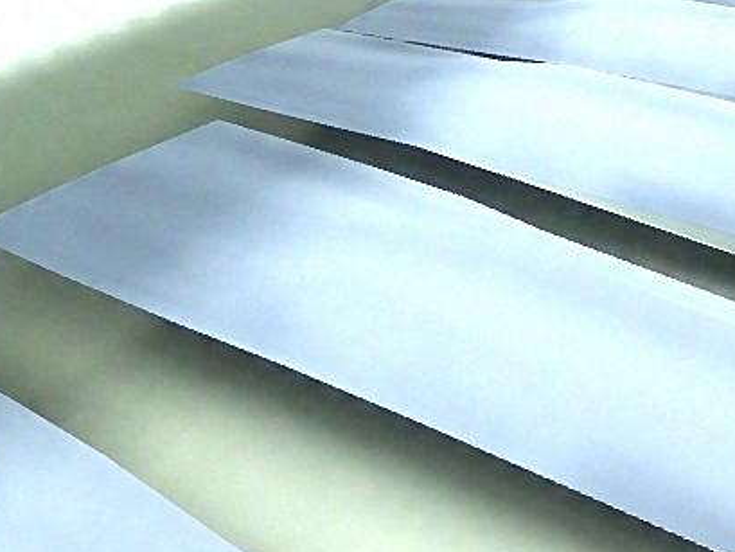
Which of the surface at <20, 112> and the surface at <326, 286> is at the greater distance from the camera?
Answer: The surface at <20, 112>.
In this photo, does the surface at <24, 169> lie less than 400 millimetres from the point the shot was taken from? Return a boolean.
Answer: True
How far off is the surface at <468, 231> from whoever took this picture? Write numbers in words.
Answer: One hundred ten millimetres.
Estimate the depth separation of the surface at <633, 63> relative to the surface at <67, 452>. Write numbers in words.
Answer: Ninety-seven millimetres.
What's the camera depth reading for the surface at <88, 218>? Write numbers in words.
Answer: One hundred twenty-eight millimetres.
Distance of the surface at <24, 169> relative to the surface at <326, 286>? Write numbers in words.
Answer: One hundred millimetres.
